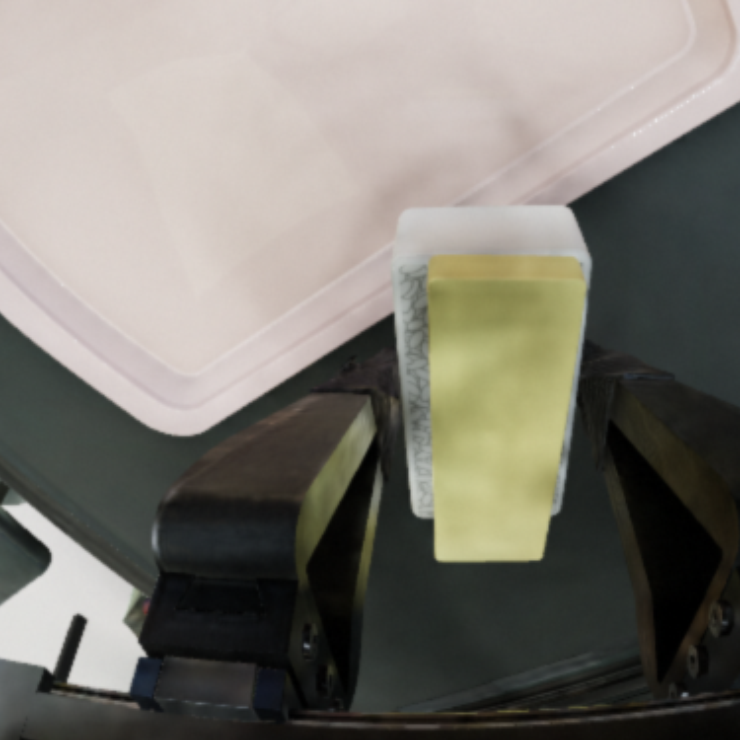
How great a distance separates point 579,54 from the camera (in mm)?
135

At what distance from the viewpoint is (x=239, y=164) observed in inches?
6.28

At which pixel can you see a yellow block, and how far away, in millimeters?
(514,324), 107 millimeters

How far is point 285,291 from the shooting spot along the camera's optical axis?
183 millimetres

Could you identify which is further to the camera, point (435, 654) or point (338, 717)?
point (435, 654)

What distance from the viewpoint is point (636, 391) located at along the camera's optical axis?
4.22 inches

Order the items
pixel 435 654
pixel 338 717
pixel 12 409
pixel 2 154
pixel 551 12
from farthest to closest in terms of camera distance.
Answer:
pixel 435 654
pixel 12 409
pixel 2 154
pixel 551 12
pixel 338 717

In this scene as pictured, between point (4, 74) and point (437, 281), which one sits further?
point (4, 74)

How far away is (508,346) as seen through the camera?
11.0 cm

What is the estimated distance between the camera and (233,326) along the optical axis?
0.19 m

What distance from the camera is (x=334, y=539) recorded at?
11.8 centimetres

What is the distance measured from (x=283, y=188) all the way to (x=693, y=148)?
0.349ft

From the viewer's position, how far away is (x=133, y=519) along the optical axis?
259 millimetres

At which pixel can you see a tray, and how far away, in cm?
(229,62), 14.2 cm

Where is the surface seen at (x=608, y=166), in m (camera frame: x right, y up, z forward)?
(0.055, 0.048, 0.140)

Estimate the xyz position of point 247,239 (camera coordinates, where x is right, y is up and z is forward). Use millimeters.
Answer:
(-34, 35, 174)

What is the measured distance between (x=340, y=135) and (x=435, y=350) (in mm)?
71

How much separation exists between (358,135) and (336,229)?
1.07 inches

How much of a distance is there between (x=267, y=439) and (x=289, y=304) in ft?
0.30
